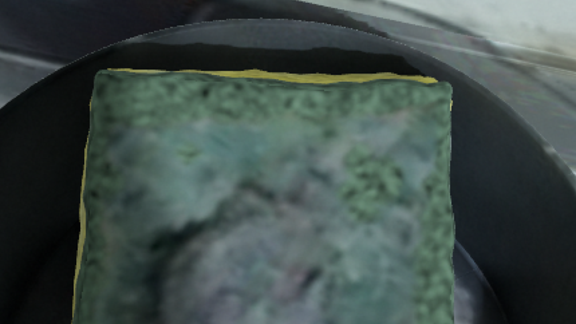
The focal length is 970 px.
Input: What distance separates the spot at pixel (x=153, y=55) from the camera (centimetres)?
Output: 21.3 cm
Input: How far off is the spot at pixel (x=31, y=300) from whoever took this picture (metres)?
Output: 0.218 m
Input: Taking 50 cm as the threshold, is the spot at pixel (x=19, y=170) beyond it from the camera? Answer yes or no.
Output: no
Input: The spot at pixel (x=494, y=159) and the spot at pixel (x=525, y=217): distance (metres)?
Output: 0.014 m
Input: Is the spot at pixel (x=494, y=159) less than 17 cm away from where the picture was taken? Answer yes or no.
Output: no
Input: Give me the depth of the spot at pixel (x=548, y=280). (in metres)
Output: 0.209 m
